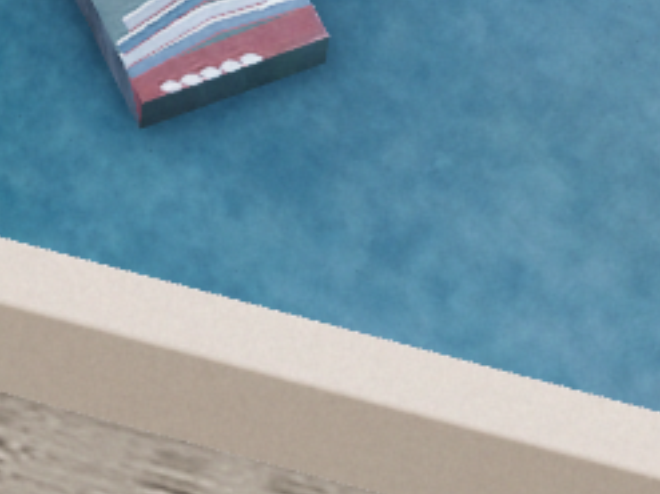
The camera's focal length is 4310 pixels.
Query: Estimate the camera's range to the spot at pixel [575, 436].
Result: Around 0.84 m.
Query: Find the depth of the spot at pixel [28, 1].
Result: Around 2.04 m.
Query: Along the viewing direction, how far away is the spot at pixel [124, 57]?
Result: Around 2.01 m.
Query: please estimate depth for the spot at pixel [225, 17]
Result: Around 2.02 m.
